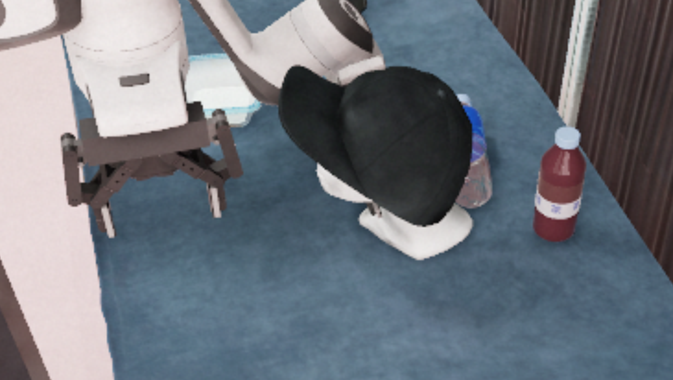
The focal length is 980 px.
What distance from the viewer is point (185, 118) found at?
0.734 m

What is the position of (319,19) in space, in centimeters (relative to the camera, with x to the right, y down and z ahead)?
(-2.0, -22.4, 132.3)

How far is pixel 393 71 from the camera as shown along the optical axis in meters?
1.132

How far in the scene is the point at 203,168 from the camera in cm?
85.7

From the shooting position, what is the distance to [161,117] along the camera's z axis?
72.5 centimetres

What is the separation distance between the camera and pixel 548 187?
1.234 metres

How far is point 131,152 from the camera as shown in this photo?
751 millimetres

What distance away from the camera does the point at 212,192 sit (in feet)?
2.895

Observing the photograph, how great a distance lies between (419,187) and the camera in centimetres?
112.3

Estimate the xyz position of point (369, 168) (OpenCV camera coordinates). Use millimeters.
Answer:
(38, -23, 1112)

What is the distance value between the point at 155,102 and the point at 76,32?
75 mm

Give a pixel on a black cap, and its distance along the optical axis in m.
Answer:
(375,126), 1.106 m
